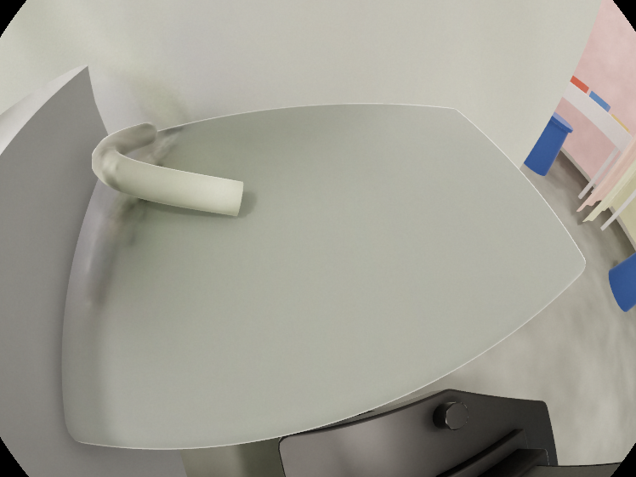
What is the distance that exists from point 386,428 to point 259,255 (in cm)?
44.5

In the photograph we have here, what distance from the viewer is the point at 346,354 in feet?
0.240

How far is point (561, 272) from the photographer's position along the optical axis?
96 millimetres

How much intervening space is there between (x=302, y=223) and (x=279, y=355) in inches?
1.99

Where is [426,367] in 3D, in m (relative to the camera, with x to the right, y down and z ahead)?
(0.035, 0.042, 0.071)

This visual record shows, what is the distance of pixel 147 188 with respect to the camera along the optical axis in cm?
8.0

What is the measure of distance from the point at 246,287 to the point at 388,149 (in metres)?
0.106

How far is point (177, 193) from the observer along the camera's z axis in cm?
8.4

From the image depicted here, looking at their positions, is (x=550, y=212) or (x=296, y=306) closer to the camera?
(x=296, y=306)

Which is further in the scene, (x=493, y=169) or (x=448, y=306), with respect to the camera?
(x=493, y=169)

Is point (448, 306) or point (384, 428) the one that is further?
point (384, 428)

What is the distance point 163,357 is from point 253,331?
32 millimetres

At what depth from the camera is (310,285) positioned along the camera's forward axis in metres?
0.086

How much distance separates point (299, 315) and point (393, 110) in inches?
6.20

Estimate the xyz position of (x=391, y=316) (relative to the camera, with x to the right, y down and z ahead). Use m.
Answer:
(0.024, 0.026, 0.081)

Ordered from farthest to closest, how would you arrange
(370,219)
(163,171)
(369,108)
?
(369,108), (370,219), (163,171)

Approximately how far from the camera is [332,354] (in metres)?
0.073

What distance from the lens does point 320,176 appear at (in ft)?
0.385

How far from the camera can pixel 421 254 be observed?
9.6cm

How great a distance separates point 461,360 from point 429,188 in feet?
0.269

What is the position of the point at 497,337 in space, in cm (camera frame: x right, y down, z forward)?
(7.0, 3.8, 7.9)

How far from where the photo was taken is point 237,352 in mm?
71

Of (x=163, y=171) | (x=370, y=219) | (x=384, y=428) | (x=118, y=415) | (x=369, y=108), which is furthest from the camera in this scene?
(x=384, y=428)
